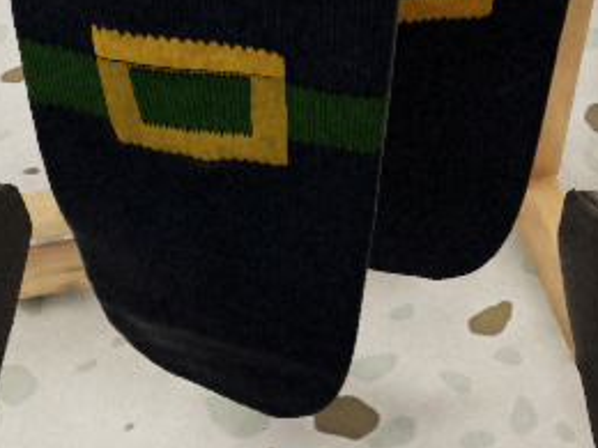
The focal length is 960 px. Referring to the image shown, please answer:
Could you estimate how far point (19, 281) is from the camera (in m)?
0.15

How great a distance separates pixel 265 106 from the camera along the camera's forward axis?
0.17 meters

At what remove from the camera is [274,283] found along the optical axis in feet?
0.70

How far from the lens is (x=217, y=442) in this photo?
0.30 m

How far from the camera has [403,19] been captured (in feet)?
0.66

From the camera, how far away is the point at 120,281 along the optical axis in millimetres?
232

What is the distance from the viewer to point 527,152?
233mm

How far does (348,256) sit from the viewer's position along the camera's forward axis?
20.1 centimetres

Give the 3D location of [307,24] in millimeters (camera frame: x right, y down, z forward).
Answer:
(1, -33, 155)

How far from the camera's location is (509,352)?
1.040 ft
